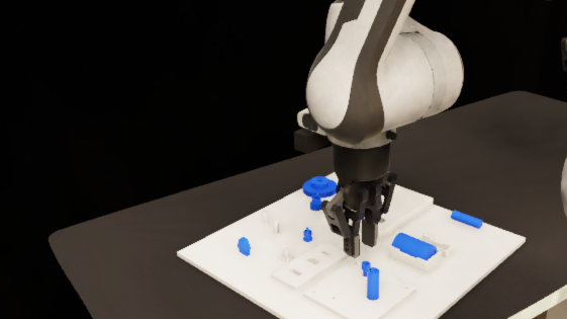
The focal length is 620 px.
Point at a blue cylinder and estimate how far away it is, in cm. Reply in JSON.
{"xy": [461, 216], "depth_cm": 99.7}
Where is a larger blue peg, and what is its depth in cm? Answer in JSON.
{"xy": [371, 286], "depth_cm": 81.1}
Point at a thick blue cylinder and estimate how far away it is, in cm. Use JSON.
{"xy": [424, 248], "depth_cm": 88.2}
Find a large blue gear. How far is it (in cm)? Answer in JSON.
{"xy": [311, 187], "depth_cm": 111.3}
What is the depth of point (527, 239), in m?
0.966
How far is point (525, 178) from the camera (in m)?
1.152
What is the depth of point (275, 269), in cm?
90.4
